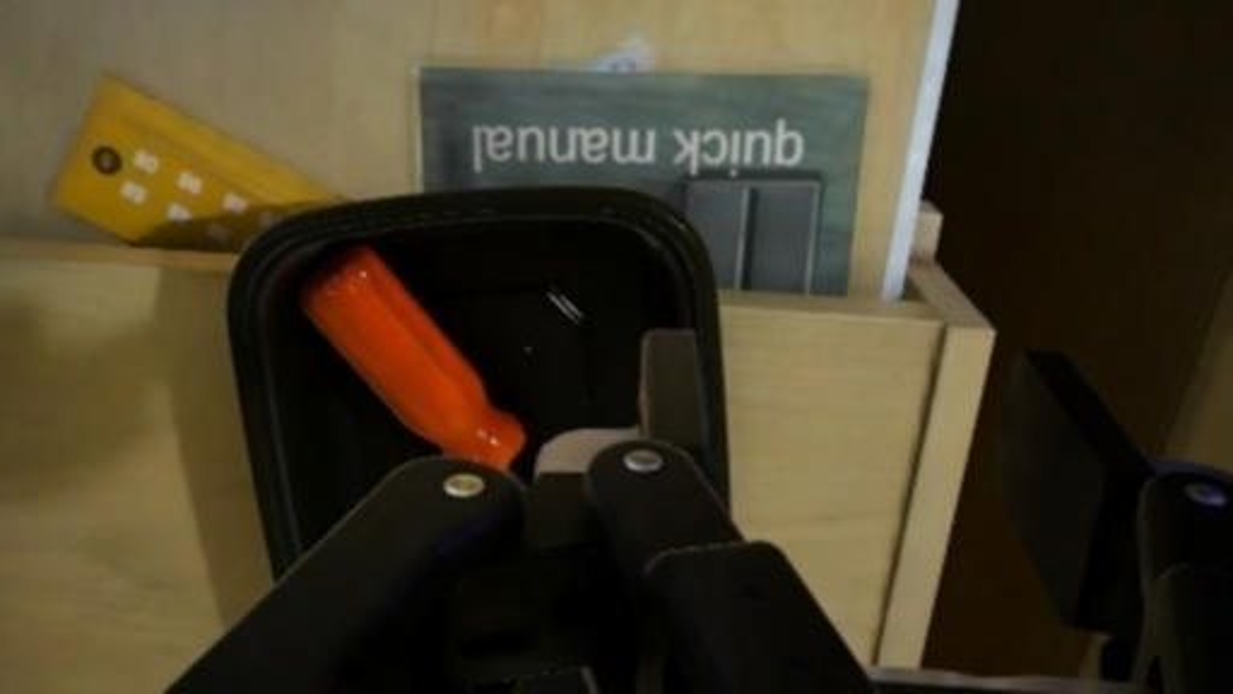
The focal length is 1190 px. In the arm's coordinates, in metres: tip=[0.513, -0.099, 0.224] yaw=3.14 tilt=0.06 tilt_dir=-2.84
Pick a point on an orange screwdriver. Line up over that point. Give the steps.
Orange screwdriver: pixel (343, 290)
Where the gripper would land: (692, 76)
Error right in the picture: about -0.108 m
Error up in the picture: about -0.056 m
Picture right, in the arm's axes = (cos(yaw), sin(yaw)) = (cos(3.14), sin(3.14)) = (-1.000, 0.002)
Picture up, in the arm's axes = (-sin(yaw), cos(yaw)) = (-0.002, -1.000)
Move = error right * picture right + error up * picture up = -0.108 * (-1.000, 0.002) + (-0.056) * (-0.002, -1.000) = (0.108, 0.056) m
Goal = tip + move = (0.513, -0.099) + (0.108, 0.056) = (0.621, -0.043) m
Distance to move = sqrt(0.108^2 + 0.056^2) = 0.122 m
Lined up before the move (within 0.02 m)? 0.122 >= 0.02, so no
